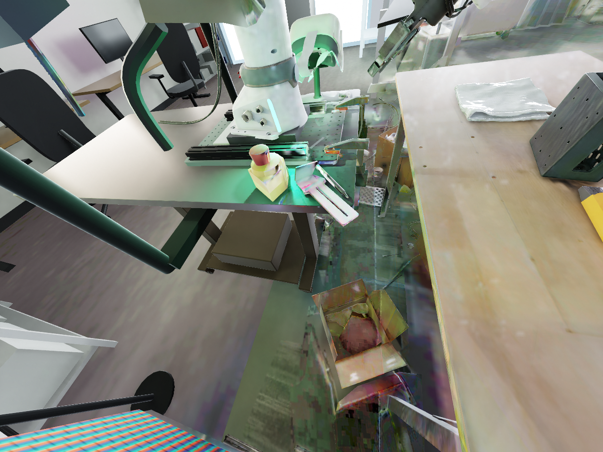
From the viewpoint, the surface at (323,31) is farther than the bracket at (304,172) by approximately 0.122 m.
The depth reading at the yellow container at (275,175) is 0.400 m.
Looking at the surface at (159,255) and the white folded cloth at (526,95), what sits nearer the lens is the surface at (159,255).
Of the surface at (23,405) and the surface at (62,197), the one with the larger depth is the surface at (23,405).
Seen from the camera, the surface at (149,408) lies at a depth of 0.968 m.
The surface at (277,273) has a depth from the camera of 1.159 m.
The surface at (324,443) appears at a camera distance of 0.808 m.
